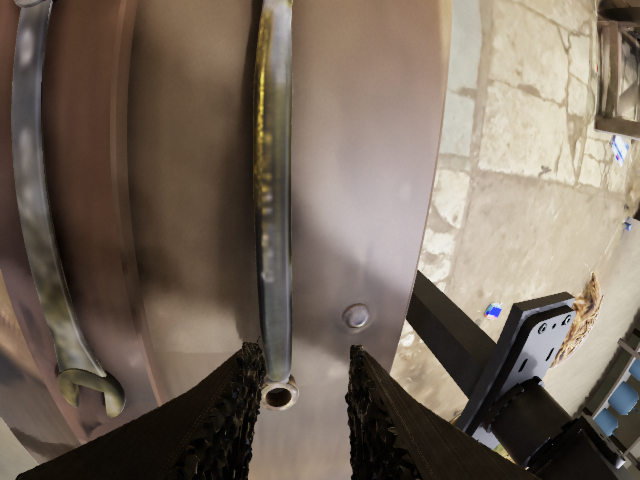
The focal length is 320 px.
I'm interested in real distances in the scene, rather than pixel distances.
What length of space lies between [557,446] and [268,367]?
23.3 cm

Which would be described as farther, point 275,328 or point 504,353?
point 504,353

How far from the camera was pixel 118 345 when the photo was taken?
121 mm

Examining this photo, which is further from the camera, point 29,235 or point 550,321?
point 550,321

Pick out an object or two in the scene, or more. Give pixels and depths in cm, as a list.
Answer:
- silver combination wrench (38,221): 8.7 cm
- white packet (615,144): 82.1 cm

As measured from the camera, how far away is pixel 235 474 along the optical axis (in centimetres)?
6.2

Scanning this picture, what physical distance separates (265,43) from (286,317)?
4.23 inches

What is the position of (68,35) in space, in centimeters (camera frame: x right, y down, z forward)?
(-8.9, -7.2, 7.1)

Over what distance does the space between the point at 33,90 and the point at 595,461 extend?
341 millimetres

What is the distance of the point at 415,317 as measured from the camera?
0.375m

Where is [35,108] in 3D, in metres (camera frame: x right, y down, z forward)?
(-0.098, -0.046, 0.073)

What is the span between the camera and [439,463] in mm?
36

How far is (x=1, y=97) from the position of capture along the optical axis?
7.0 cm

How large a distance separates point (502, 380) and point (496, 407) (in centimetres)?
2.9

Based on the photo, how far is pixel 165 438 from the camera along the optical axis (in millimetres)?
39

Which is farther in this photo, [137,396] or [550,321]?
[550,321]

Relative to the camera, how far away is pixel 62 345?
0.351 feet

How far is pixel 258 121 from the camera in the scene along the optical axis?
0.352ft
